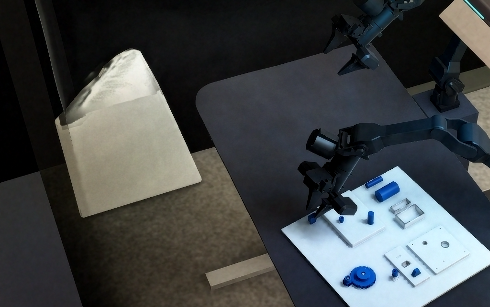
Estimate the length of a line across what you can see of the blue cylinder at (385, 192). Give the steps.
Real size ≈ 6.5 cm
Edges: (376, 198), (398, 185)
Size in pixels = √((398 − 376)² + (198 − 185)²) = 26 px
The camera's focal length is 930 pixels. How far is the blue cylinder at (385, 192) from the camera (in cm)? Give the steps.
Distance = focal length × real size ÷ size in pixels = 930 × 6.5 ÷ 26 = 232.5 cm
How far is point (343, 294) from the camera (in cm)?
222.1
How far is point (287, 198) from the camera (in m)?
2.45
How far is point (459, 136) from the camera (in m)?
2.17
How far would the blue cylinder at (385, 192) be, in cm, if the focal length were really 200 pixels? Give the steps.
Distance = focal length × real size ÷ size in pixels = 200 × 6.5 ÷ 26 = 50.0 cm
